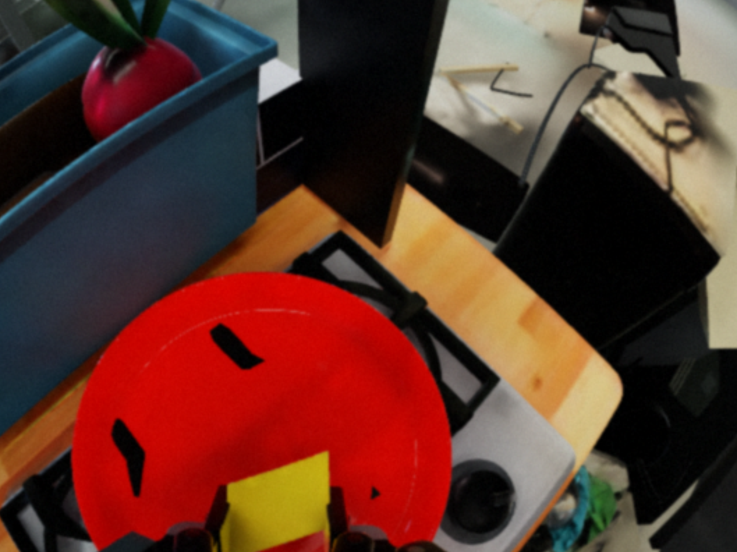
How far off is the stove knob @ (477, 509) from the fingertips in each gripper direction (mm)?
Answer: You'd move 99 millimeters right, 30 millimeters down and 35 millimeters forward.
